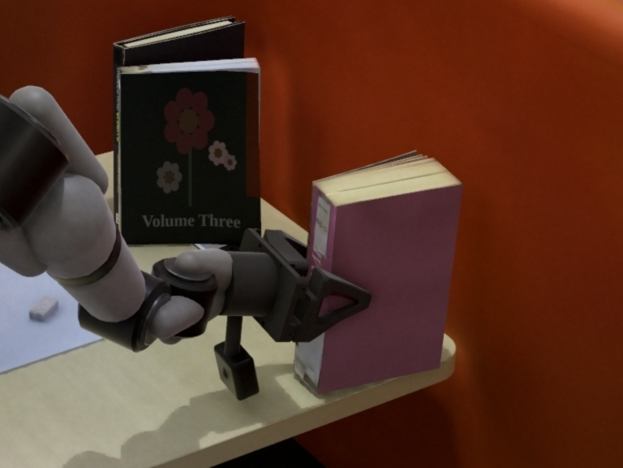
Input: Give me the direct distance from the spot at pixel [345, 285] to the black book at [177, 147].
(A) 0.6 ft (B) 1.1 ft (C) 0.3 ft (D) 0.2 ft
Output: (B)
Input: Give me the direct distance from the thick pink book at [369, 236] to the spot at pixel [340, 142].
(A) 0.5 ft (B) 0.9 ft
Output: (B)
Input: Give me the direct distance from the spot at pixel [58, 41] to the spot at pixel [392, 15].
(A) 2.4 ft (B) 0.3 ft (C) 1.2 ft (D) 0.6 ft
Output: (A)
